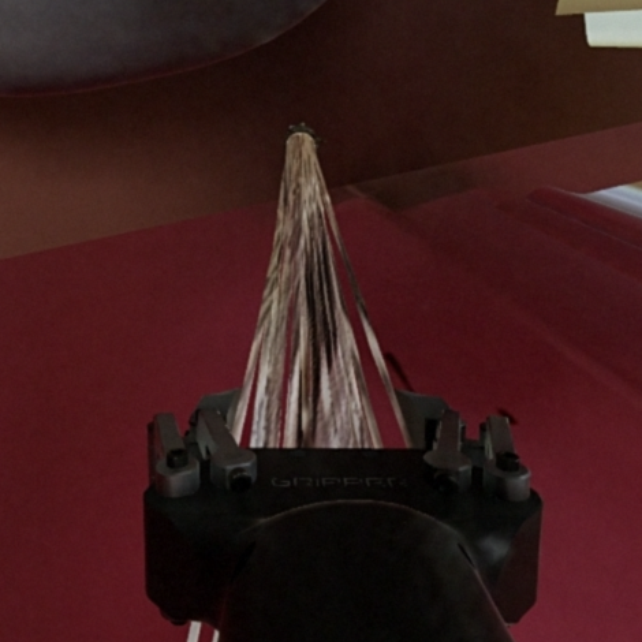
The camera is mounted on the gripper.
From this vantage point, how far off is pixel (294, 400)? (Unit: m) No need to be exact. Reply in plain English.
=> Pixel (294, 400) sits 0.19 m from the camera.
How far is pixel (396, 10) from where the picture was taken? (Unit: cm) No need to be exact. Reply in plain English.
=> Pixel (396, 10) appears at a camera distance of 63 cm.
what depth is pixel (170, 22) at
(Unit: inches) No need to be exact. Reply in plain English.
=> Measured from the camera, pixel (170, 22) is 14 in away.
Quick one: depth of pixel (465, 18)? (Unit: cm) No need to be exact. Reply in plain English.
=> In this image, the depth of pixel (465, 18) is roughly 66 cm.
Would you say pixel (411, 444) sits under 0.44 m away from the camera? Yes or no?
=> yes
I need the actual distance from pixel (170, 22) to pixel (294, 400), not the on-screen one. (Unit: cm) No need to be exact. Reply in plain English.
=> A string stretched from pixel (170, 22) to pixel (294, 400) would measure 32 cm.
